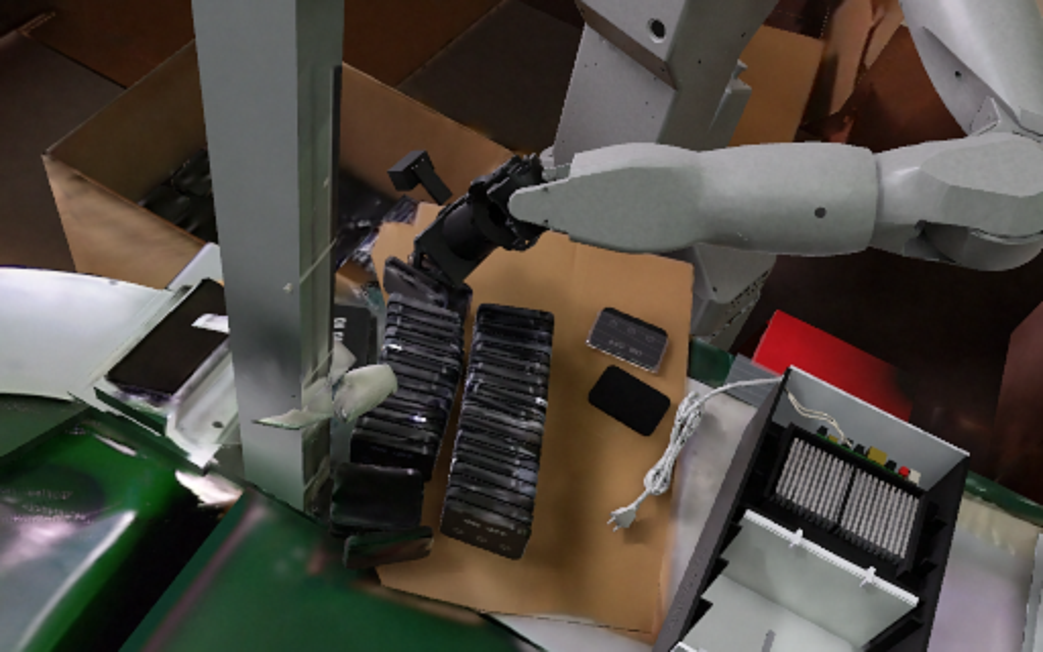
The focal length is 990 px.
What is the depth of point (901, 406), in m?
1.606
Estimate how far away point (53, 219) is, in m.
2.108
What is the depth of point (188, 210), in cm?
156.6
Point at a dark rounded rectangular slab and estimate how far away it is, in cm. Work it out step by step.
Pixel: (406, 349)
Opposite edges: (387, 340), (461, 365)
Apparent span = sqrt((461 - 387)^2 + (365 - 340)^2) = 78 px
Real span ≈ 8.4 cm
Depth = focal length * real span / apparent span = 990 * 8.4 / 78 = 106.6 cm
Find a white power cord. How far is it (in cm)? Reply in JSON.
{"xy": [661, 475], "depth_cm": 105.9}
